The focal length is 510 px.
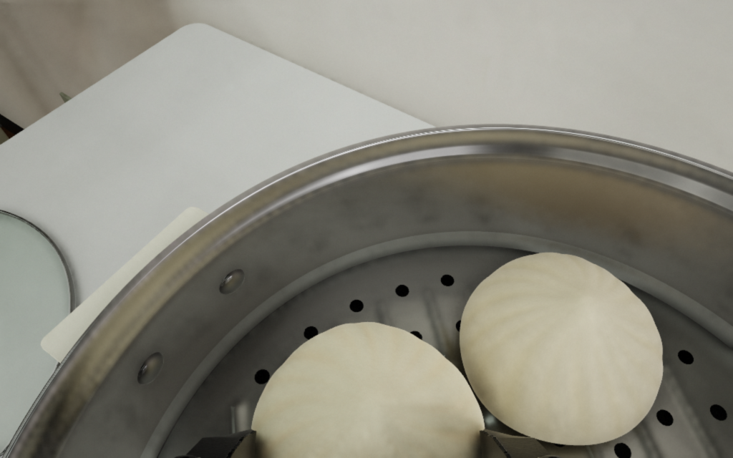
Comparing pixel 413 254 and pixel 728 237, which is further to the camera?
pixel 413 254

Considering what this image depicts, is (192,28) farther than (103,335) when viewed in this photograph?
Yes

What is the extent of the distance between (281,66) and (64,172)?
24.9 centimetres

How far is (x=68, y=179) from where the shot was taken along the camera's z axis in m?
0.48

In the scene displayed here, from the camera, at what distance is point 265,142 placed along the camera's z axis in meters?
0.51

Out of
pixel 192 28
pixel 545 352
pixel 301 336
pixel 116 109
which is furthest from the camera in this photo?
pixel 192 28

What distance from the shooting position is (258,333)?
0.779ft

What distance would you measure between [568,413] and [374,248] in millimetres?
114

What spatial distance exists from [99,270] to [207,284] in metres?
0.28

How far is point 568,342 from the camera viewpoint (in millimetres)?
187

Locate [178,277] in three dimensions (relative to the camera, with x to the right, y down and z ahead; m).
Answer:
(-0.065, 0.017, 0.176)

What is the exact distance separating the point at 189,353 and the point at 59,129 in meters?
0.42

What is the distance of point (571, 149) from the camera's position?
20.8cm

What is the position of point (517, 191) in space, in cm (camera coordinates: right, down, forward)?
(6.9, -1.7, 23.3)

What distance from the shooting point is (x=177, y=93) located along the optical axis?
550 millimetres

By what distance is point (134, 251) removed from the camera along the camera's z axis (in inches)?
16.98

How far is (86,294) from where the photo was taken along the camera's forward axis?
407 millimetres
